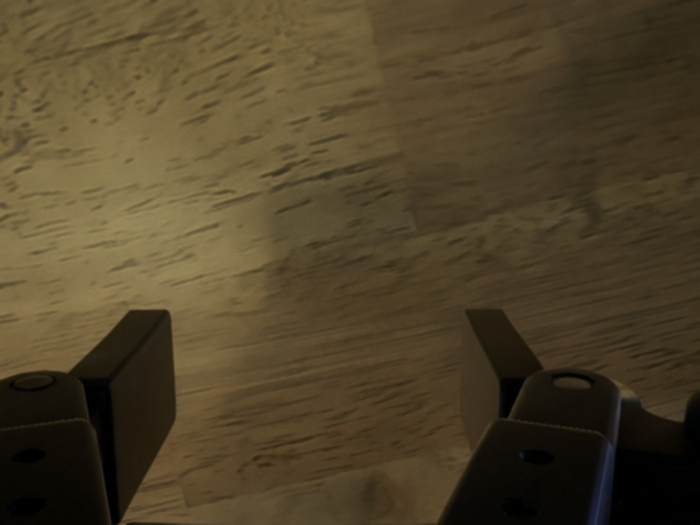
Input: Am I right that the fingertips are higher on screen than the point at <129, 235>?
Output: No.
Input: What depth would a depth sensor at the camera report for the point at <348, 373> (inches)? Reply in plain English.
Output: The z-distance from the camera to the point at <348, 373> is 9.0 in.
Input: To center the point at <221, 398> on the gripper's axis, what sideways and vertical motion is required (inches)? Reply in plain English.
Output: To line the gripper up with the point at <221, 398> in its own frame, it should move 1.2 in to the left and 1.5 in down.
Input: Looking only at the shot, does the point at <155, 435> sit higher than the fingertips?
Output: No.
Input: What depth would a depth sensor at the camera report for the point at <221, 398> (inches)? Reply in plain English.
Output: The z-distance from the camera to the point at <221, 398> is 9.0 in.
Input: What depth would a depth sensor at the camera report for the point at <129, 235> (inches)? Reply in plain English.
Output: The z-distance from the camera to the point at <129, 235> is 8.6 in.
